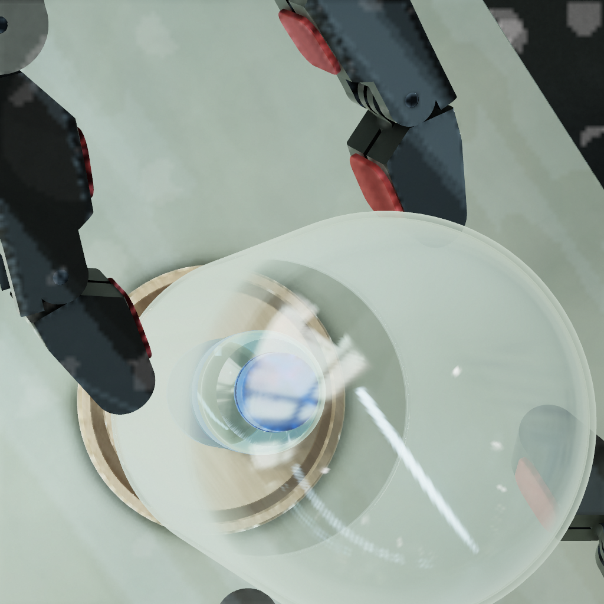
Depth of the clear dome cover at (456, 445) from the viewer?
19 in

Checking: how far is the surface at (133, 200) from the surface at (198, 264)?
2 in

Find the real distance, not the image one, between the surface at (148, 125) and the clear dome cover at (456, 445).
22 in

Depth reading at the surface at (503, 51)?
41 in

